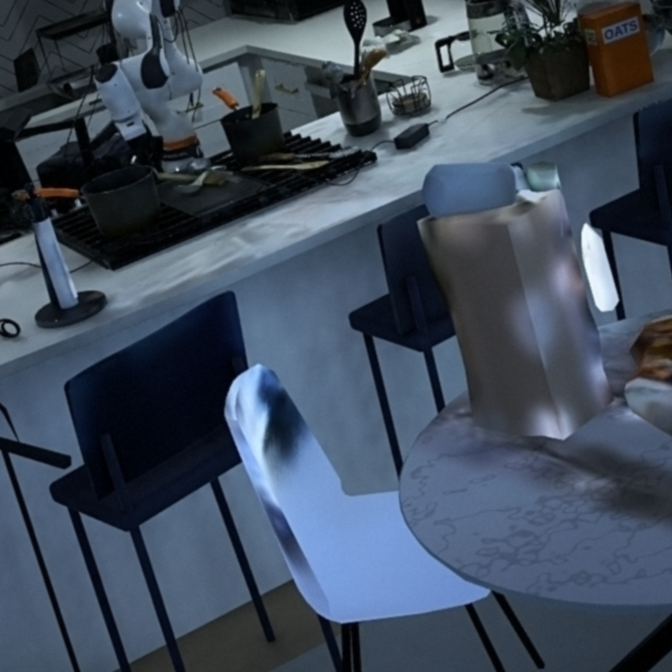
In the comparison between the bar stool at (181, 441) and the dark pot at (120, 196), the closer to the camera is the bar stool.
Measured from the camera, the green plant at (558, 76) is 14.1 ft away.
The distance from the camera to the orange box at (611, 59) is 13.8 ft.
